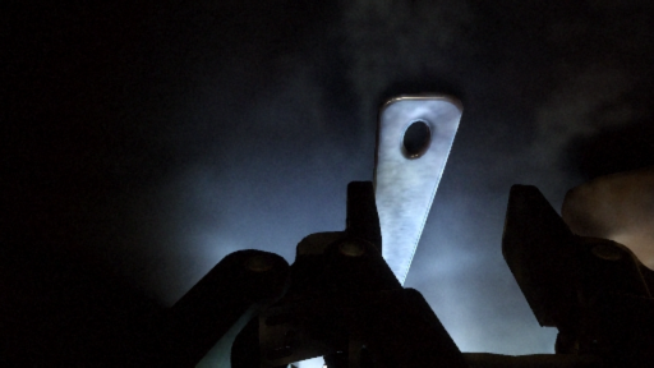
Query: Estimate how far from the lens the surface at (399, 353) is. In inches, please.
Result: 3.5
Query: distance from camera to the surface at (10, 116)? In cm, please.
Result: 15.7
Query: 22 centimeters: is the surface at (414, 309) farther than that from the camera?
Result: No.
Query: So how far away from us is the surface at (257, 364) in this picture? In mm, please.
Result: 122
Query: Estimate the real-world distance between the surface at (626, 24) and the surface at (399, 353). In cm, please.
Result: 9.2
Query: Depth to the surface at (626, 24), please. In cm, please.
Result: 13.3
